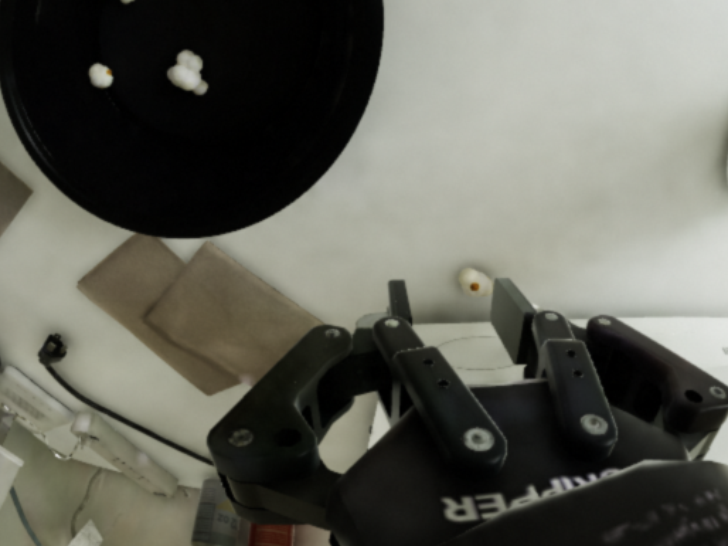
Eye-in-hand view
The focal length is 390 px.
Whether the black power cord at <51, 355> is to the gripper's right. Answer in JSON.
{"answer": false}
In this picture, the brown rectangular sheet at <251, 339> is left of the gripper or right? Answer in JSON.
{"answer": "left"}
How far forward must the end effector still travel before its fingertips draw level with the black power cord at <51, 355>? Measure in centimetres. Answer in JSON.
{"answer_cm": 8.4}
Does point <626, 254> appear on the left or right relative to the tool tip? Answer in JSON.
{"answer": "right"}
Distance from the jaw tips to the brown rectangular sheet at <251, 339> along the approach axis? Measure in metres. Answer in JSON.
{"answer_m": 0.100}
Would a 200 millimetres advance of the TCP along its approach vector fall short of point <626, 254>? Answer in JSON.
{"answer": false}
